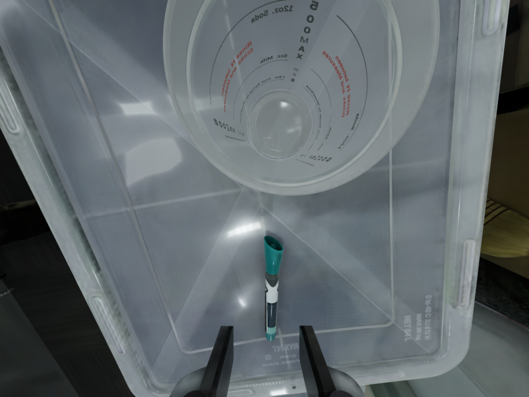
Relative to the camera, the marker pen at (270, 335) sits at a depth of 206 mm.
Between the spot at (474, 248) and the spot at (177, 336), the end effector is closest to the spot at (177, 336).
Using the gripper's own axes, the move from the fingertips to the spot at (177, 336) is 115 mm left, 86 mm down and 114 mm forward.
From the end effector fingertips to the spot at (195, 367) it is 210 mm.
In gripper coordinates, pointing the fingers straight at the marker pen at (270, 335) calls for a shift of 5 mm right and 76 mm down.
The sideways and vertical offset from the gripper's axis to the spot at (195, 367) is 95 mm left and 138 mm down.
